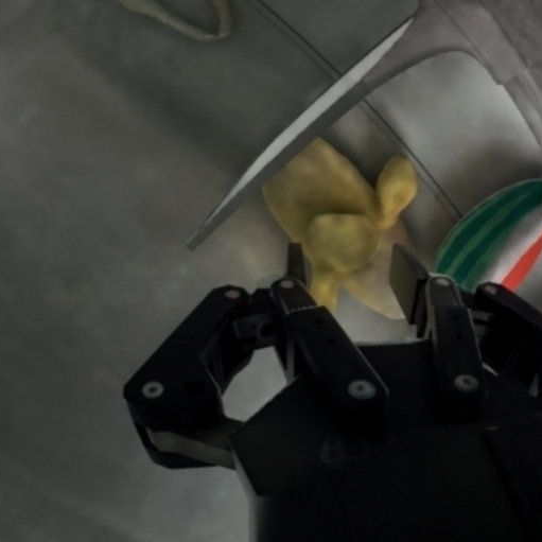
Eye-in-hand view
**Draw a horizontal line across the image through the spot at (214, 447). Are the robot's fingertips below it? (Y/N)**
N

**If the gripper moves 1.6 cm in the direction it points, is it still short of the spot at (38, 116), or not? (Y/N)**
Y

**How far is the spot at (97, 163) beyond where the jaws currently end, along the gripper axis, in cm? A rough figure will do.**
3 cm

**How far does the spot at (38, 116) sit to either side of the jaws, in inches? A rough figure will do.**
Left by 6 in

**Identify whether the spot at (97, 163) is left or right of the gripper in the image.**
Left

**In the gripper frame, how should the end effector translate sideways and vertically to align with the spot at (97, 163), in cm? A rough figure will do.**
Left by 13 cm, up by 4 cm

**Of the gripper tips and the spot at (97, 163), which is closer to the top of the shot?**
The spot at (97, 163)

